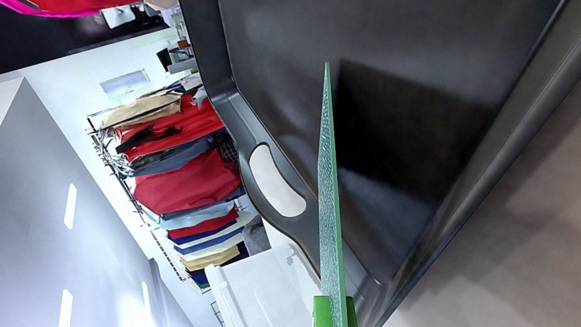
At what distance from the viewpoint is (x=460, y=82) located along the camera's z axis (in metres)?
0.097

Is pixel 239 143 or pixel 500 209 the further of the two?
pixel 239 143

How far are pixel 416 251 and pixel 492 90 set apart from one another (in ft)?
0.264

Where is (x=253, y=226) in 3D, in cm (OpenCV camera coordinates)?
(-14.0, 24.2, 128.2)

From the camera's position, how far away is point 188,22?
29.7cm

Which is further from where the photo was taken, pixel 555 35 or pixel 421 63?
pixel 421 63

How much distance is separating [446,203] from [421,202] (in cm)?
2.1

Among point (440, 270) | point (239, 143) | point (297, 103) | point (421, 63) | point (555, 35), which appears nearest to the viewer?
point (555, 35)

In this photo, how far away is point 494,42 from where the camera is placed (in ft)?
0.273

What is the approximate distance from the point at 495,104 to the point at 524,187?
27mm

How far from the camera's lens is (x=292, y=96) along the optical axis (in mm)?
219

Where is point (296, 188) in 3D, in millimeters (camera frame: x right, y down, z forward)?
(5, 20, 271)

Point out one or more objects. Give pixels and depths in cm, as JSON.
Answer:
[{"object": "green circuit board", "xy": [332, 288], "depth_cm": 11.0}]

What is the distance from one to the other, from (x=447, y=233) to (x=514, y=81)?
0.138 feet

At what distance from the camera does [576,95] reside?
7.4cm

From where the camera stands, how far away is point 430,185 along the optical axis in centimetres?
12.9

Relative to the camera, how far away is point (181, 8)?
0.286 m

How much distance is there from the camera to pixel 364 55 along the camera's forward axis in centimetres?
13.3
